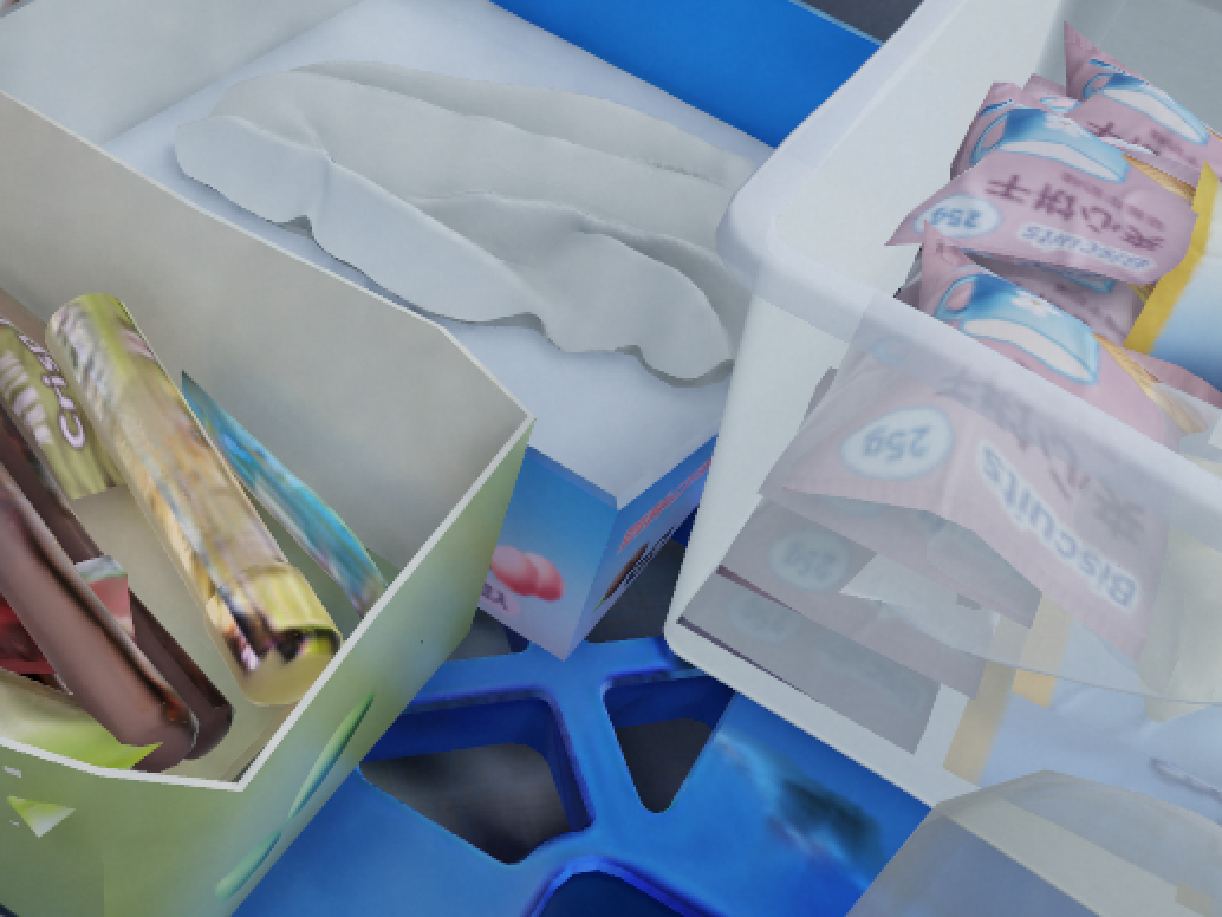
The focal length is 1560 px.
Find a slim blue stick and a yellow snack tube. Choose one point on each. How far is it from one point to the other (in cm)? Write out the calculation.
Slim blue stick: at (362, 594), depth ≈ 38.5 cm
Yellow snack tube: at (291, 625), depth ≈ 35.2 cm
Difference in the image plane ≈ 1.4 cm
Depth difference = 38.5 − 35.2 = 3.3 cm
Distance = √(difference in the image plane² + depth difference²) = √(1.4² + 3.3²) = 3.6 cm
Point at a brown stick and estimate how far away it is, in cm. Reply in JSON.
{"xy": [105, 696], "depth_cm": 30.1}
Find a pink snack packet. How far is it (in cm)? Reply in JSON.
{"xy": [1081, 213], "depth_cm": 42.5}
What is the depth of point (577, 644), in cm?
42.5
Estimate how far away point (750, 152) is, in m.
0.612
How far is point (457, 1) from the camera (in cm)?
65.2
